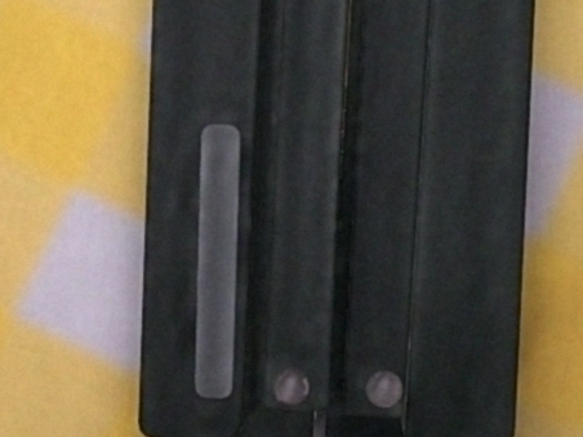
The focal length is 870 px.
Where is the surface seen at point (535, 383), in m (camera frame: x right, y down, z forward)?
(0.046, 0.031, 0.158)

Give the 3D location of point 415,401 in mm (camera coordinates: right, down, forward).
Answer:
(21, 31, 143)

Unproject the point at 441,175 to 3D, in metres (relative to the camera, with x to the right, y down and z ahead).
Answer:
(0.025, -0.007, 0.141)

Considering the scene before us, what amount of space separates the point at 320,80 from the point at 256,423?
2.44 inches

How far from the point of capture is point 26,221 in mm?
165

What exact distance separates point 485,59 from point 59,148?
79 millimetres

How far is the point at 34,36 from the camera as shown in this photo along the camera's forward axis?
0.534 ft

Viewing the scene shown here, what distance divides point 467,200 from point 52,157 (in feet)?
0.253

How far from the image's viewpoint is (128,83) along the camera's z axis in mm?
162

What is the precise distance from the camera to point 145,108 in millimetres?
162

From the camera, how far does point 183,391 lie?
0.147m

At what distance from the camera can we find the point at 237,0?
14.2 cm

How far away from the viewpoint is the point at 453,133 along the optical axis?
14.0cm

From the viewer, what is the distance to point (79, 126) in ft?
0.534

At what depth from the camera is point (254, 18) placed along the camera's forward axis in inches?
5.59
